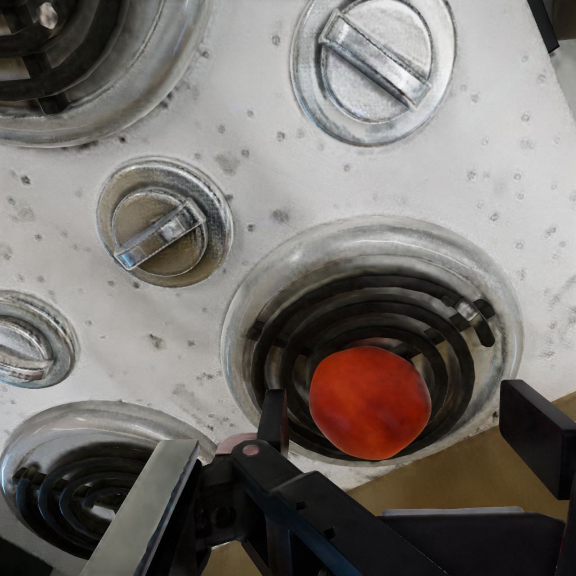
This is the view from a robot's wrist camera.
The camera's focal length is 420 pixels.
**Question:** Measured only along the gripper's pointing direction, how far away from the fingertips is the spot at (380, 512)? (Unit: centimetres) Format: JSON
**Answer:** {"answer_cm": 4.0}

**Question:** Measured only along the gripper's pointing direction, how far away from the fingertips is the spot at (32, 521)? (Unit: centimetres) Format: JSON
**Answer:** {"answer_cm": 4.2}

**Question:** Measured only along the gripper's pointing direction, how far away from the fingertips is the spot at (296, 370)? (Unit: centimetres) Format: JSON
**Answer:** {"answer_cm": 2.7}

